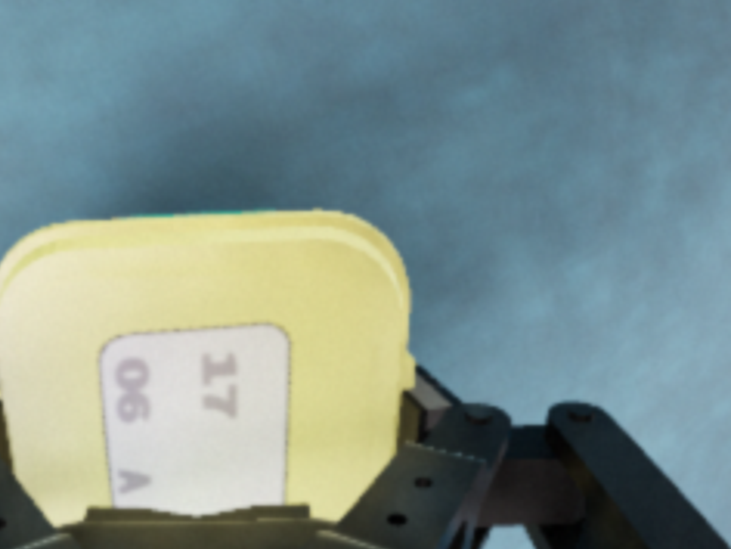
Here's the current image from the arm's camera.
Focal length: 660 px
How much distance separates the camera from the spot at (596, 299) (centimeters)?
About 20.3 centimeters from the camera.
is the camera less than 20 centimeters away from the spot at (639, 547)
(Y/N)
Y.
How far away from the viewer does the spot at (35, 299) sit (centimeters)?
Depth: 9.9 centimeters.
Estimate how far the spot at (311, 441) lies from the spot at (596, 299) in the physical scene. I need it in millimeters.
I'd say 121 millimeters.
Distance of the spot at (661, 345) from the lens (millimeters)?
Roughly 215 millimeters.
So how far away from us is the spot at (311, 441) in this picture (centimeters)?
Its depth is about 11.8 centimeters.
